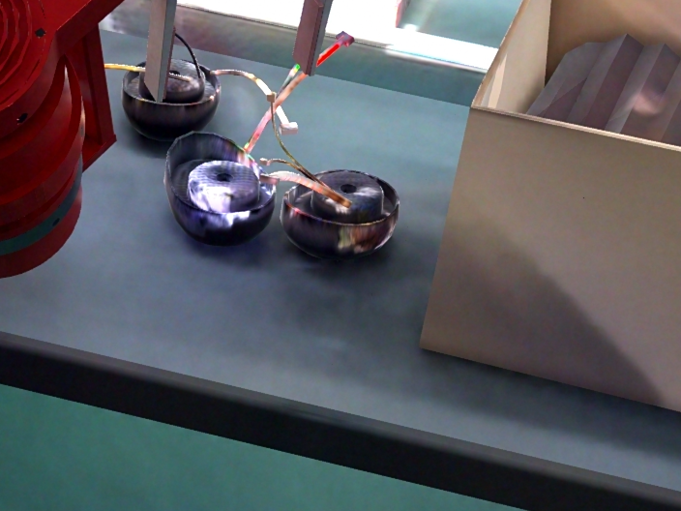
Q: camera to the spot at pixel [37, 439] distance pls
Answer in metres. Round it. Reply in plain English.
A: 2.4 m.
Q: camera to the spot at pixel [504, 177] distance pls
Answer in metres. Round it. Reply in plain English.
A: 1.2 m.
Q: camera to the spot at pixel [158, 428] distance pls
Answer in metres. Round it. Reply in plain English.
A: 2.4 m.
